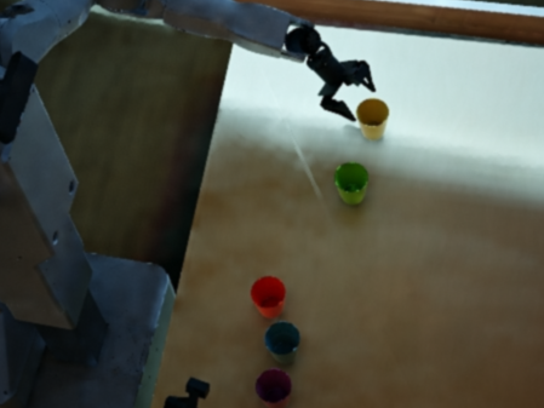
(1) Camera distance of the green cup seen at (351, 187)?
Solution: I'd estimate 3.39 m.
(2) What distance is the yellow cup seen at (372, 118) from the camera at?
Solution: Roughly 3.45 m.
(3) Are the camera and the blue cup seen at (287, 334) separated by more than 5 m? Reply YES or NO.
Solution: NO
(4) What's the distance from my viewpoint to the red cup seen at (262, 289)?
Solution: 3.25 m or so.
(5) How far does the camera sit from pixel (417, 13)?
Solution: Somewhere near 3.57 m.
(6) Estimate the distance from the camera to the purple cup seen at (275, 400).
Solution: It's about 3.17 m away.
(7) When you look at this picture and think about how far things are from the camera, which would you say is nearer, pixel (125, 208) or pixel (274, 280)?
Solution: Pixel (274, 280) is the nearer one.
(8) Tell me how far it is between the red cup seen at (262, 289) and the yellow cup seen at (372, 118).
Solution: I'd say 0.52 m.
